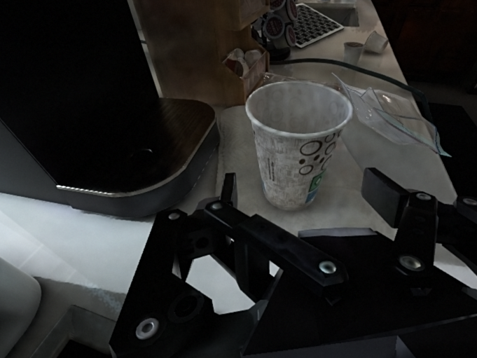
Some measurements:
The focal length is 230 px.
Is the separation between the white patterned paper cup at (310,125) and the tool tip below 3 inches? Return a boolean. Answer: False
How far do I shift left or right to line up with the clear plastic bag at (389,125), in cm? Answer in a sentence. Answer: The lateral move that lines the hand up with the clear plastic bag at (389,125) is 13.0 centimeters to the right.
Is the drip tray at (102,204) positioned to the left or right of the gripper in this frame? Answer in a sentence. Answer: The drip tray at (102,204) lies to the gripper's left.
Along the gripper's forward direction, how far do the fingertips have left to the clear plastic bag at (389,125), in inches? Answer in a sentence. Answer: The clear plastic bag at (389,125) lies ahead of the gripper tips, along the gripper axis, by 3.9 inches.
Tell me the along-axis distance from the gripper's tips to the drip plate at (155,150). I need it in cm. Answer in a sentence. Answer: Along the tool axis, the drip plate at (155,150) sits beyond the tool tip by 11.9 centimeters.
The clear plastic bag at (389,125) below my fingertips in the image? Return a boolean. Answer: False.
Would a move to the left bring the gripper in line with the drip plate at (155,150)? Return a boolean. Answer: True
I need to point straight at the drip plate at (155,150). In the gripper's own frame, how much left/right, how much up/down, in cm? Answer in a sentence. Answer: The sideways and vertical offset from the gripper's axis to the drip plate at (155,150) is 14.4 centimeters to the left and 1.9 centimeters down.
